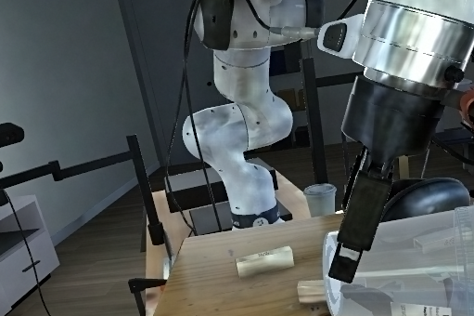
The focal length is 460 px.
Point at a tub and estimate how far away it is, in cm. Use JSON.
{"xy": [321, 201], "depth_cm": 126.0}
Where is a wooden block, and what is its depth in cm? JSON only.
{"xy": [259, 262], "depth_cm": 60.8}
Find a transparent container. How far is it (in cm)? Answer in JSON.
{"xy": [391, 283], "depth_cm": 39.5}
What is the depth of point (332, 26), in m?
0.395
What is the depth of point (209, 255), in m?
0.703
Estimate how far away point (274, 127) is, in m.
1.031
